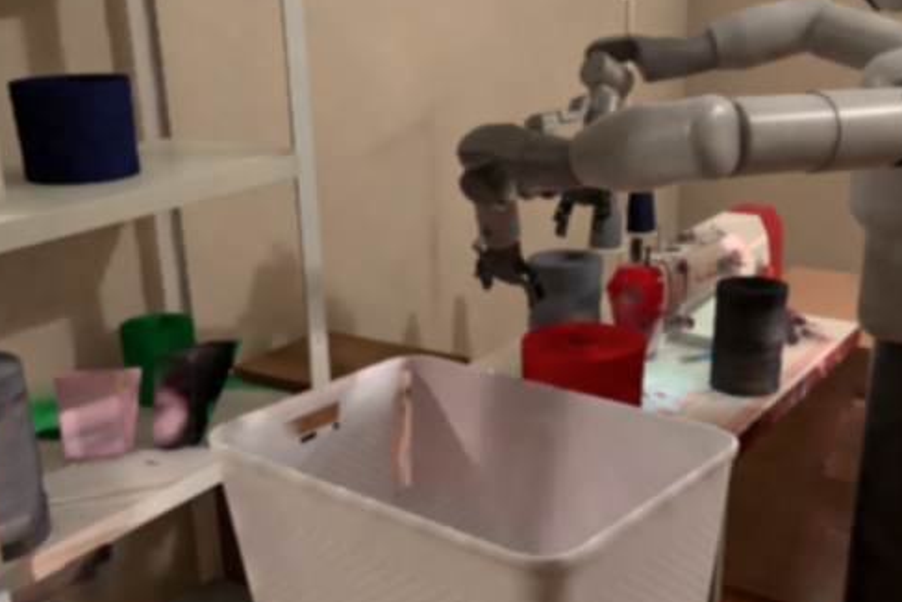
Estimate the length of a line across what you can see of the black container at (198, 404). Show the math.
Real size: about 14.5 cm
Edge pixels: (198, 344), (198, 442)
Size in pixels = 442 - 344 = 98 px
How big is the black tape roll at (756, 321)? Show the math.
Real size: about 20.0 cm
Edge pixels: (744, 397), (753, 276)
Size in pixels = sqrt((753 - 744)^2 + (397 - 276)^2) = 121 px
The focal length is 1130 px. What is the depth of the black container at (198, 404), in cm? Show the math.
Depth = focal length * real size / size in pixels = 1130 * 14.5 / 98 = 167.2 cm
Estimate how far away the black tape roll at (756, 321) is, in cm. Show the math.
Depth = focal length * real size / size in pixels = 1130 * 20.0 / 121 = 186.8 cm
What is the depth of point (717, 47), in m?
1.788
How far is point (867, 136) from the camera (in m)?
1.253
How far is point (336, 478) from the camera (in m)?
1.402
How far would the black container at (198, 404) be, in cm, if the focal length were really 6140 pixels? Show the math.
Depth = focal length * real size / size in pixels = 6140 * 14.5 / 98 = 908.5 cm
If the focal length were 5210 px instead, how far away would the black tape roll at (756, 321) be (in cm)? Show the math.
Depth = focal length * real size / size in pixels = 5210 * 20.0 / 121 = 861.2 cm
